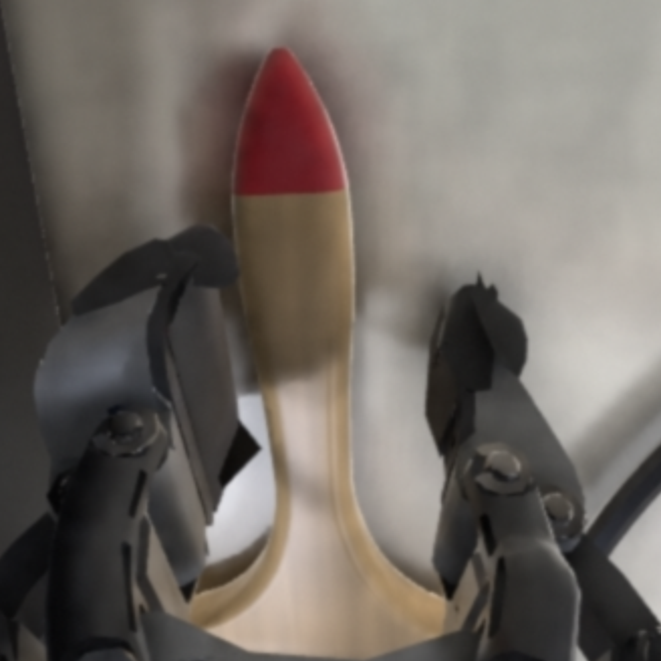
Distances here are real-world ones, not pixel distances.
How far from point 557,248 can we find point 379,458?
0.219ft

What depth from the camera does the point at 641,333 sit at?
13.4 cm

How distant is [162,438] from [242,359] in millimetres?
64

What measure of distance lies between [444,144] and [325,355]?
4.9 cm

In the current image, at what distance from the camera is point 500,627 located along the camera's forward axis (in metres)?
0.065

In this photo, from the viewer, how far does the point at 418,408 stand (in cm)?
14.7

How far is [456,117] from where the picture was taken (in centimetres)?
12.1

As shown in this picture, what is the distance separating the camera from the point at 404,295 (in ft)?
0.447

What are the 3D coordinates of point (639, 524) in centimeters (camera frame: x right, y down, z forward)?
(8.1, 5.1, 15.4)

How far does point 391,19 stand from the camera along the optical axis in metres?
0.115

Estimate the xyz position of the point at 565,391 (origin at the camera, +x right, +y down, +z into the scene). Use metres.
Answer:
(0.056, 0.015, 0.142)

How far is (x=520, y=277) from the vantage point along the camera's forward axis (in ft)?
0.433

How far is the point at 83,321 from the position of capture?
0.293 ft

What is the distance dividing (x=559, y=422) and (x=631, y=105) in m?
0.071

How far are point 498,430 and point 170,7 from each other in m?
0.100

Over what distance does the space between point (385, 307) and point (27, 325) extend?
80 mm

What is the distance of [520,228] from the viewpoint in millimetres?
128

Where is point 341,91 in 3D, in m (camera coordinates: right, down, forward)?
(0.002, -0.047, 0.121)
